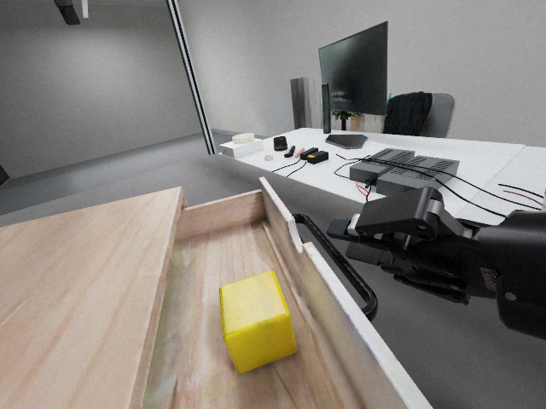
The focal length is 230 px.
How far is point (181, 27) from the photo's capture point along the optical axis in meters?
1.058

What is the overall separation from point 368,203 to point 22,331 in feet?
0.840

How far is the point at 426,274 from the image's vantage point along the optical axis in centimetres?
18.3

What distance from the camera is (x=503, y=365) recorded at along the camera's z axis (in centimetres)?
25.9

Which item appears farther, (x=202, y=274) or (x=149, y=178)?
(x=149, y=178)

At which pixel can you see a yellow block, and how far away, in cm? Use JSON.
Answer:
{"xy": [255, 300], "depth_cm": 17.7}

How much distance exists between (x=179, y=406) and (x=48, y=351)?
0.314ft

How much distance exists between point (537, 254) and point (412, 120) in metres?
1.756

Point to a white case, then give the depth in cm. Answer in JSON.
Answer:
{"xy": [237, 146], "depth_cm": 120.3}

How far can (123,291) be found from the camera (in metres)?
0.164

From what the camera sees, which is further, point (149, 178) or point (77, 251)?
point (149, 178)

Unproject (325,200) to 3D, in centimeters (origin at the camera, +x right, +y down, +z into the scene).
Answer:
(15.3, -1.1, 65.8)

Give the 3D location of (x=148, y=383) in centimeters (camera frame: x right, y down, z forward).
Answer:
(-10.1, 14.6, 18.3)

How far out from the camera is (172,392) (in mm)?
175

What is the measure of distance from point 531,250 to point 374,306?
9.7cm

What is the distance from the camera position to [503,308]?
0.125 m

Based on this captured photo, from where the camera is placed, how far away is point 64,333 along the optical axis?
0.458 ft

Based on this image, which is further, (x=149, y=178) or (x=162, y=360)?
(x=149, y=178)

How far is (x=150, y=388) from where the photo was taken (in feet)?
0.589
